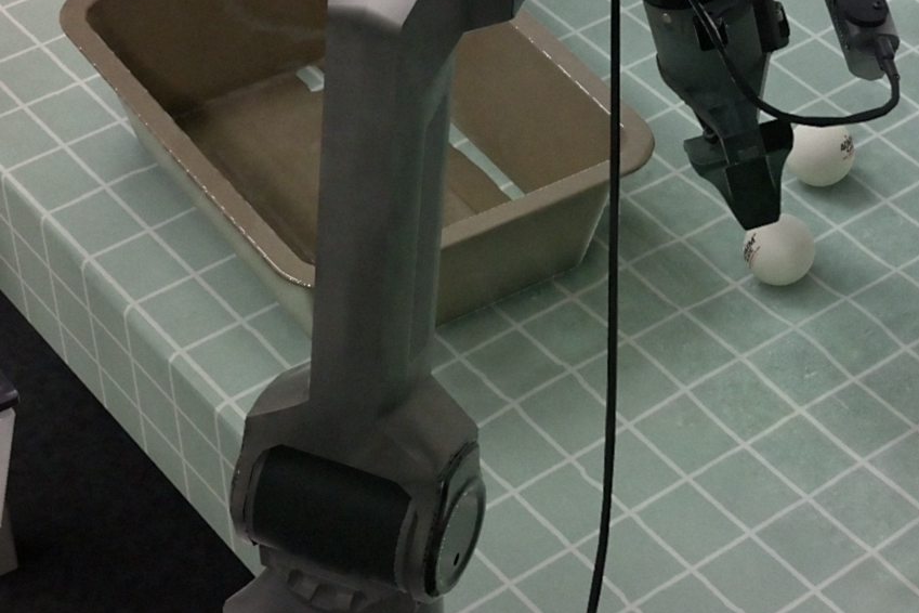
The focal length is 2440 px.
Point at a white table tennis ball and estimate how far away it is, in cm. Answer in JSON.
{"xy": [787, 243], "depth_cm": 135.0}
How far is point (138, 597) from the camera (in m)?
2.137
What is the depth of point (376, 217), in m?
0.942
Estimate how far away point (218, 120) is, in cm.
147.0
